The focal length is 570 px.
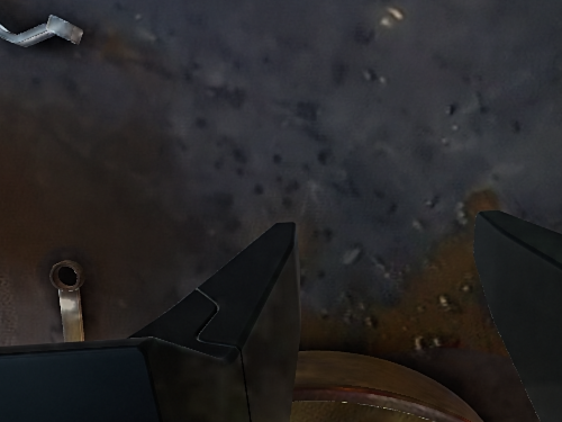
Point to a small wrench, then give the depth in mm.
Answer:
(71, 316), 248 mm

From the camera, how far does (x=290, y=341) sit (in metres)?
0.092

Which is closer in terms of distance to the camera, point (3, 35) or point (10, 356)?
point (10, 356)

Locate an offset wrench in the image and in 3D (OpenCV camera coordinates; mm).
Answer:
(57, 27), at (-85, -70, 226)

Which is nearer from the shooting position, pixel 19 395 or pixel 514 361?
pixel 19 395

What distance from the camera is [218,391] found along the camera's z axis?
5.4 cm

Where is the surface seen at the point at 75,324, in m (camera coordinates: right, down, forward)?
(-0.087, 0.048, 0.249)

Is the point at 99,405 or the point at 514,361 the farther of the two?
the point at 514,361

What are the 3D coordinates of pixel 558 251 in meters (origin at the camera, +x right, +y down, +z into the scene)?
(0.041, 0.006, 0.081)

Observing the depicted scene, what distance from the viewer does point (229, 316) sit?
0.226 ft

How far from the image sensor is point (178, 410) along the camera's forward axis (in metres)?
0.044

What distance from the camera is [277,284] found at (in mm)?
81

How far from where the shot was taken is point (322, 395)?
177 millimetres

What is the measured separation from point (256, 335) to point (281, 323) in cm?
1.6

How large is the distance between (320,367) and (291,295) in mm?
133

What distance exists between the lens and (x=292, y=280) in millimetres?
94

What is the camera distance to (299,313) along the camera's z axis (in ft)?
0.333

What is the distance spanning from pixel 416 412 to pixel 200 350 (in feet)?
0.440

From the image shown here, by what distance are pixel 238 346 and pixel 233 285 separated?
1.8 centimetres
